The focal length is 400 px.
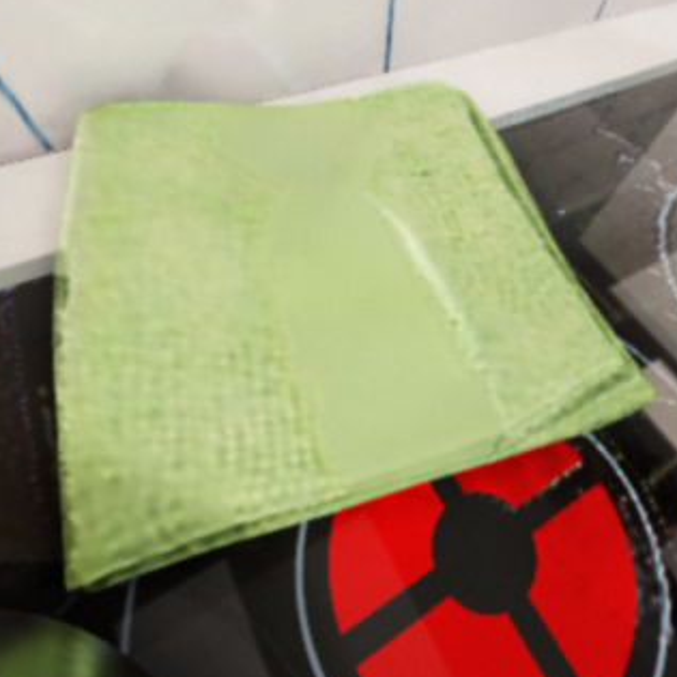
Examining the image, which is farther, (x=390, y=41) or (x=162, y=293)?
(x=390, y=41)

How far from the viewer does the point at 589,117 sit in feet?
0.367

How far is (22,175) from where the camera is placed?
0.109 metres

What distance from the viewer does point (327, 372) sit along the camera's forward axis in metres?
0.070

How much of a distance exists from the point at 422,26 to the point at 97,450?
14.2 centimetres

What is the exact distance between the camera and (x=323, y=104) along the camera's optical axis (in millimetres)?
106

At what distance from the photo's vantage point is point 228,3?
9.9 cm

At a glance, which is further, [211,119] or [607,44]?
[607,44]

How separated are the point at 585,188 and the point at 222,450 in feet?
0.356

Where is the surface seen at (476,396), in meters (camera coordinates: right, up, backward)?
(0.026, -0.010, -0.068)

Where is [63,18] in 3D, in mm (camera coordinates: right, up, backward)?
(-55, 68, -92)

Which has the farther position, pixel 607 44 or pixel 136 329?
pixel 607 44

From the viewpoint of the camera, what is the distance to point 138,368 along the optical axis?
0.237 ft

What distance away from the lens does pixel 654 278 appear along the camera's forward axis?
3.34 inches

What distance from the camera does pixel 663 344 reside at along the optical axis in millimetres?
77

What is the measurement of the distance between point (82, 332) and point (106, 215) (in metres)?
0.026

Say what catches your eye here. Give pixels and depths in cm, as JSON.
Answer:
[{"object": "green cloth", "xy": [452, 312], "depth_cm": 7.4}]

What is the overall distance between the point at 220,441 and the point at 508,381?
0.162 feet
